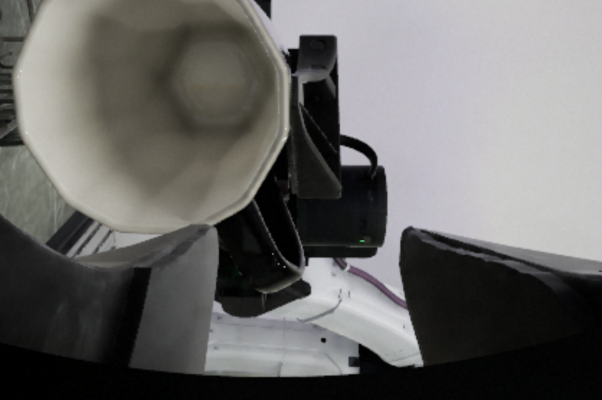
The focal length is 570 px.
What's the depth to the faceted cup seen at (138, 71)? Report lengths in centimeters.
=> Roughly 25.5 cm.
What lateral correction lines the TCP up with the dark wire dish rack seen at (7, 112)? Report lengths in centimeters.
=> My estimate is 19.3 cm to the left.
Horizontal alignment with the faceted cup requires moving which way, left or right?
=> It's left for the faceted cup.
from the fingertips, is point (131, 78) under 40 cm away
=> Yes
I need to know whether point (222, 71) is less than 9 cm from the hand's fingertips.
=> No
Give the lateral move that would center the gripper on point (164, 171). Report lengths in centimeters.
=> It comes to 5.1 cm to the left.
